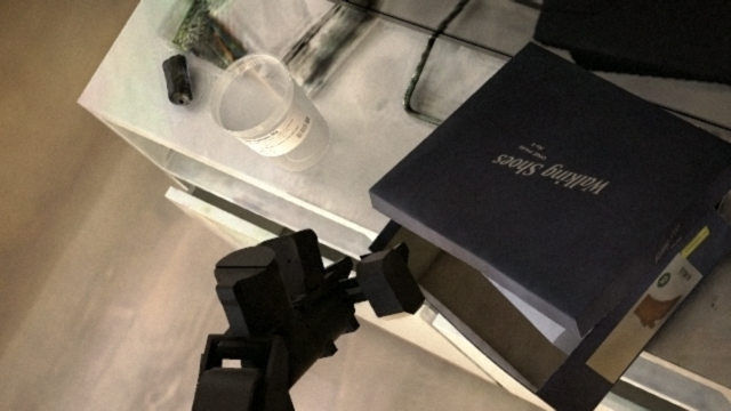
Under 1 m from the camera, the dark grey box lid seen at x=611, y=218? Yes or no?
No
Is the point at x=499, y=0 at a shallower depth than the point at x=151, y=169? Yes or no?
Yes
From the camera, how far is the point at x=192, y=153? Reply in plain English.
Maybe 2.6 m.
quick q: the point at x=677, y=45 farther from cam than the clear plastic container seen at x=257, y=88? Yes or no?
No
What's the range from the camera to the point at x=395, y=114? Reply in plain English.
Estimated at 2.5 m.
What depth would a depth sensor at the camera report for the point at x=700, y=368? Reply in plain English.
Roughly 2.1 m from the viewpoint.
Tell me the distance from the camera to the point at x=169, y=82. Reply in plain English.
Looks like 2.6 m.
